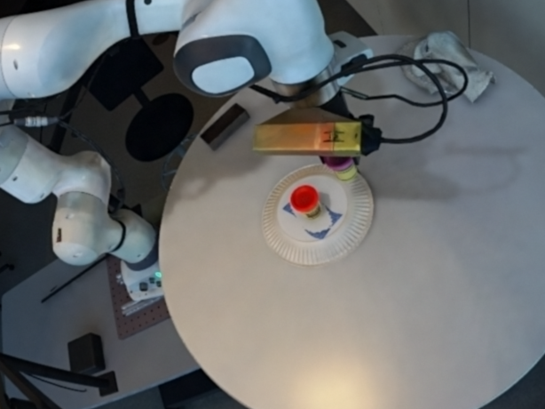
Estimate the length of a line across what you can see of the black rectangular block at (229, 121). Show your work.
True size: about 12.8 cm
Endpoints: (205, 144), (244, 108)
Apparent size = sqrt((244 - 205)^2 + (144 - 108)^2) = 53 px
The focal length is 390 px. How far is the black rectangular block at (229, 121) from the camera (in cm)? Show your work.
Distance = focal length * true size / apparent size = 390 * 12.8 / 53 = 94.2 cm
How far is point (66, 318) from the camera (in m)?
1.057
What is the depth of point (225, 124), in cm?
91.6
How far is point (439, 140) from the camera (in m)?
0.739
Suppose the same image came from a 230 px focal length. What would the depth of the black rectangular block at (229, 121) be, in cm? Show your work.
Distance = focal length * true size / apparent size = 230 * 12.8 / 53 = 55.5 cm
